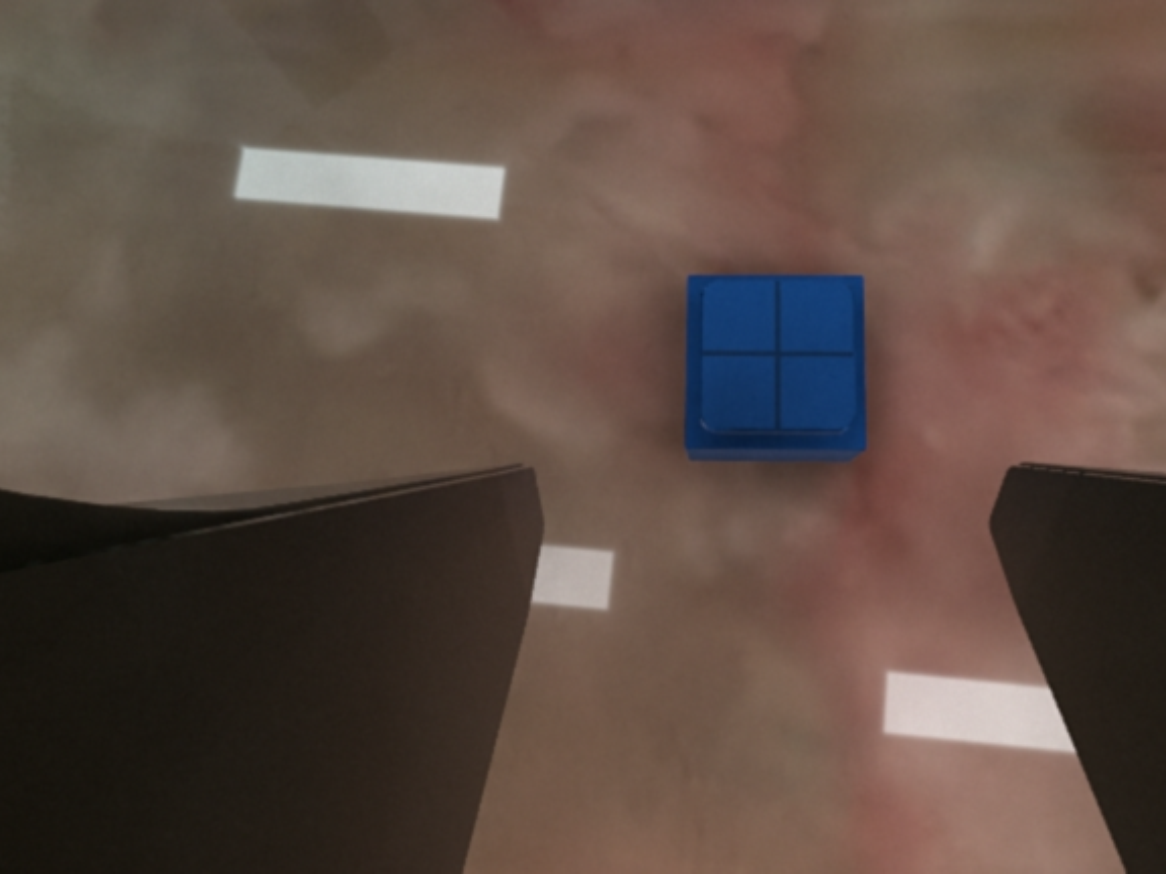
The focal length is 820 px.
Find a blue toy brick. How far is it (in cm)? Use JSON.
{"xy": [747, 338], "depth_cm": 14.1}
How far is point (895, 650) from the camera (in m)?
0.156
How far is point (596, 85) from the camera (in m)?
0.174
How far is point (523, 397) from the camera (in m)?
0.165
